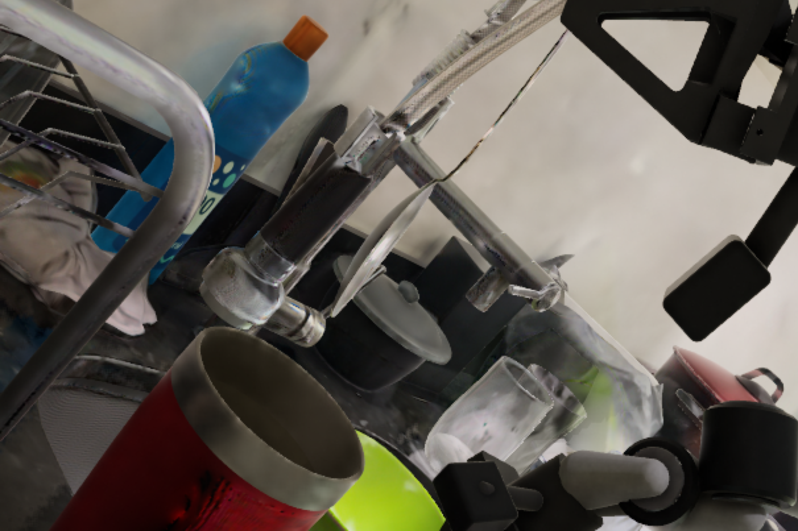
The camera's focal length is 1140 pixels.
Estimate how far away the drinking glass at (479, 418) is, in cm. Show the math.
Real size: about 7.0 cm
Edge pixels: (459, 398), (512, 451)
Size in the image = sqrt((512 - 459)^2 + (451 - 398)^2) = 75 px
Depth = focal length * real size / size in the image = 1140 * 7.0 / 75 = 106.4 cm
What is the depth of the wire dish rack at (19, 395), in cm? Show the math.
Real size: about 6.5 cm
Edge pixels: (25, 196), (204, 196)
Size in the image = 204 - 25 = 179 px
Depth = focal length * real size / size in the image = 1140 * 6.5 / 179 = 41.4 cm
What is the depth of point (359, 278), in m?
0.516
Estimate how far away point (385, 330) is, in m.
1.042
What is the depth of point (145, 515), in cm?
45.8
